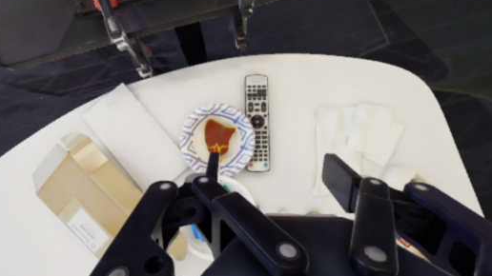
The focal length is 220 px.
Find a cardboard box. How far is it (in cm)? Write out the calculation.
Position in the image: (69, 176)
Edges: (58, 218), (113, 164)
Size in pixels = sqrt((113 - 58)^2 + (218 - 164)^2) = 77 px
True size: about 15.3 cm
Distance = focal length * true size / size in pixels = 220 * 15.3 / 77 = 43.7 cm
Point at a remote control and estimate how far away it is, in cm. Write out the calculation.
Position in the image: (256, 107)
Edges: (256, 74), (258, 172)
Size in pixels = sqrt((258 - 256)^2 + (172 - 74)^2) = 98 px
True size: about 20.6 cm
Distance = focal length * true size / size in pixels = 220 * 20.6 / 98 = 46.2 cm
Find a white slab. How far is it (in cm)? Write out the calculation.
Position in the image: (145, 140)
Edges: (115, 157), (157, 122)
Size in pixels = sqrt((157 - 115)^2 + (157 - 122)^2) = 55 px
True size: about 11.5 cm
Distance = focal length * true size / size in pixels = 220 * 11.5 / 55 = 46.0 cm
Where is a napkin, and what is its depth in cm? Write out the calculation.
Position in the image: (382, 137)
Edges: (363, 155), (384, 106)
Size in pixels = sqrt((384 - 363)^2 + (155 - 106)^2) = 53 px
True size: about 11.8 cm
Distance = focal length * true size / size in pixels = 220 * 11.8 / 53 = 49.0 cm
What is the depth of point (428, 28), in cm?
128.4
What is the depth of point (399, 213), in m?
0.106
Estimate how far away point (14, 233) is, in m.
0.466
